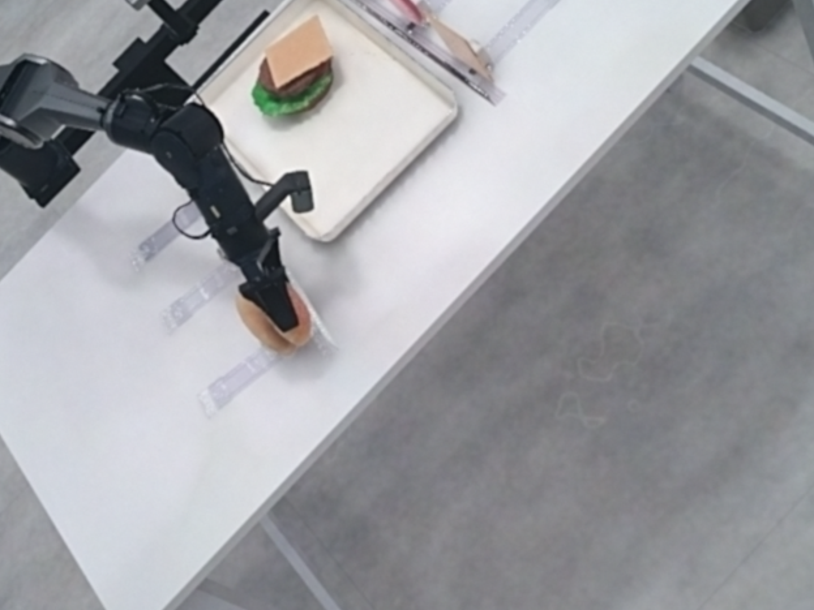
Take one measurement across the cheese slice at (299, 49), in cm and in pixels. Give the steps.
True span ≈ 8.5 cm
Edges: (270, 67), (326, 34)
Span in pixels = sqrt((326 - 270)^2 + (67 - 34)^2) = 65 px
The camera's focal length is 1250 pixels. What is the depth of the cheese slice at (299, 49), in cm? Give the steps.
Distance = focal length * true span / span in pixels = 1250 * 8.5 / 65 = 163.5 cm
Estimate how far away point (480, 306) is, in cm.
229.8
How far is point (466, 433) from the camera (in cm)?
218.8
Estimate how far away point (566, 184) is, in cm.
140.9
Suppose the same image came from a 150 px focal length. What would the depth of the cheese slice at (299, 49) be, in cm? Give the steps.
Distance = focal length * true span / span in pixels = 150 * 8.5 / 65 = 19.6 cm
